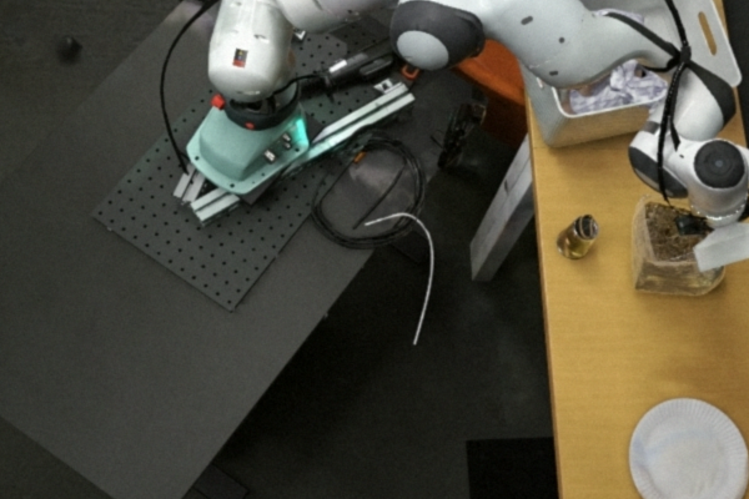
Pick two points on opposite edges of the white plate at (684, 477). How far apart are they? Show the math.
Real span ≈ 22.7 cm
Edge pixels: (629, 462), (748, 462)
Span in pixels = 748 - 629 = 119 px
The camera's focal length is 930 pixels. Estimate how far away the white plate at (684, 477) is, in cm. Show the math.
Distance from the camera = focal length * real span / span in pixels = 930 * 22.7 / 119 = 177.4 cm
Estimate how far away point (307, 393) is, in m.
2.345
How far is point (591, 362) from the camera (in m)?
1.718
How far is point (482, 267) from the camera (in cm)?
240.0
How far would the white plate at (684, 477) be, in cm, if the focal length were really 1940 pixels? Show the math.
Distance from the camera = focal length * real span / span in pixels = 1940 * 22.7 / 119 = 370.1 cm
